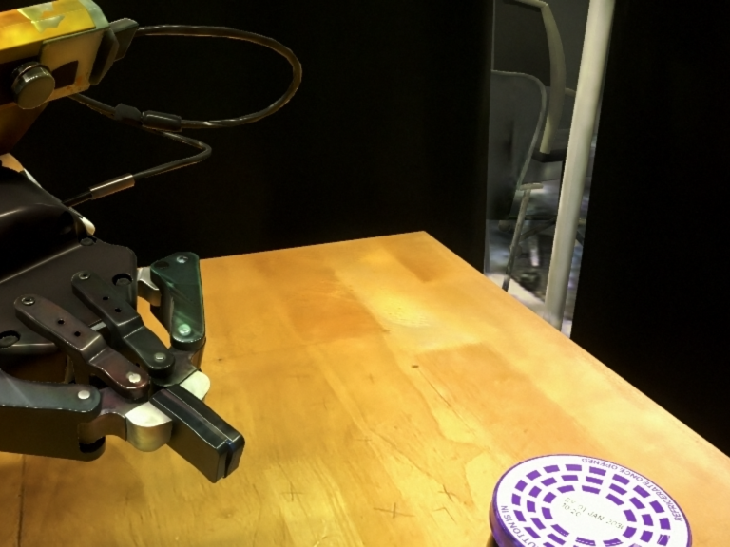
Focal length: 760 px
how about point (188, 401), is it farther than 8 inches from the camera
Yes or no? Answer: yes
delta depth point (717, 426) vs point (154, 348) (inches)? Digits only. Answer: 24
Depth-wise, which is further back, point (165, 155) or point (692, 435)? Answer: point (165, 155)
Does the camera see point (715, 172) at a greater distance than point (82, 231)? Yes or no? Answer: yes
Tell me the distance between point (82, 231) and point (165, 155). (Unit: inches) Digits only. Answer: 20
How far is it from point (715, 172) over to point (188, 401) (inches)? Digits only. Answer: 29
